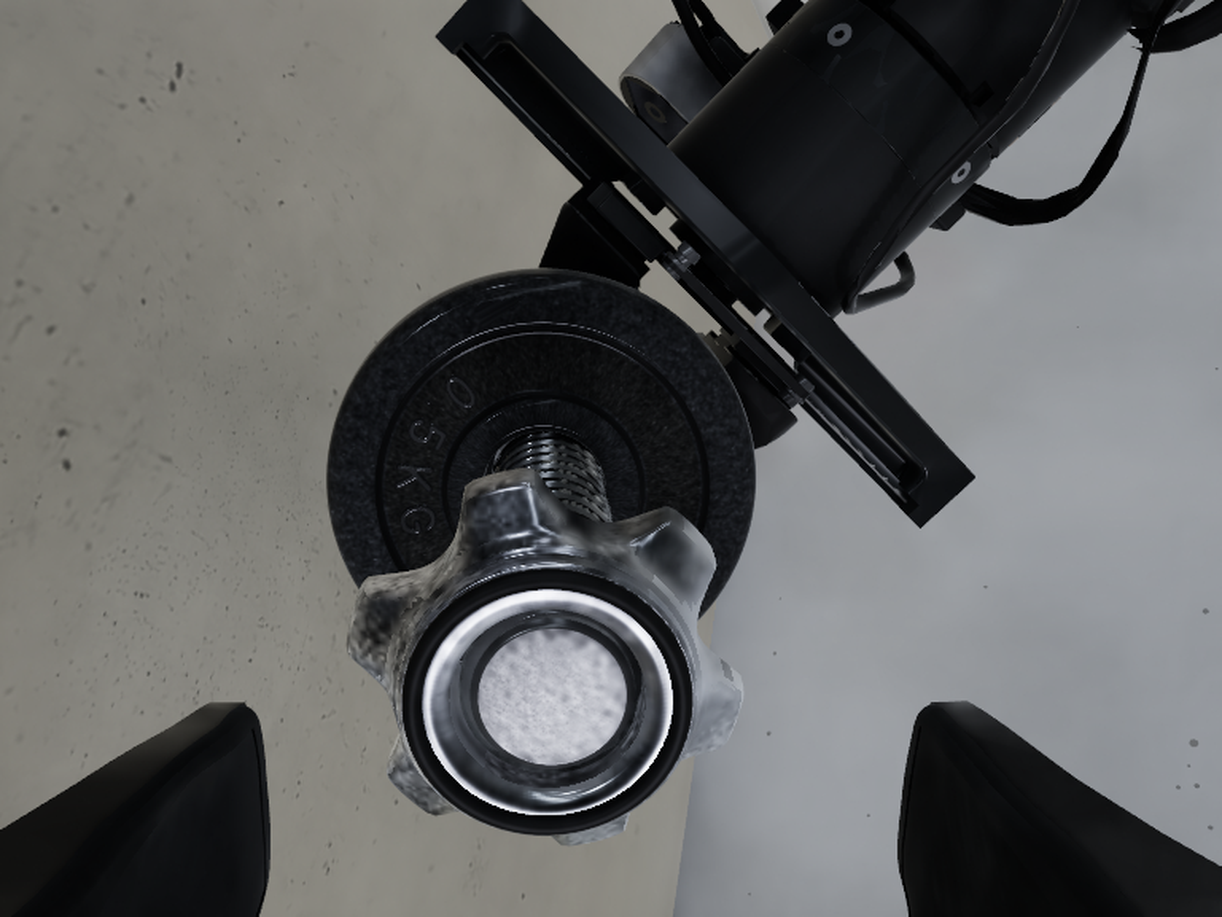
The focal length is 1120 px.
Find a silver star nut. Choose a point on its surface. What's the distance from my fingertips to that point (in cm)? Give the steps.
Where the fingertips would meet: pixel (583, 799), depth ≈ 12.0 cm
Silver star nut: pixel (587, 572), depth ≈ 13.9 cm
Ahead = object depth − fingertip depth = 13.9 − 12.0 = 1.9 cm
Right of the fingertips ≈ 0.0 cm
Down from the fingertips ≈ -2.3 cm
Distance = √(ahead² + right² + down²) = √(1.9² + 0.0² + (-2.3)²) = 3.0 cm
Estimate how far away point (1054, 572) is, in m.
0.66
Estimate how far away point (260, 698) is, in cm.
40.0
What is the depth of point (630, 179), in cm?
25.7
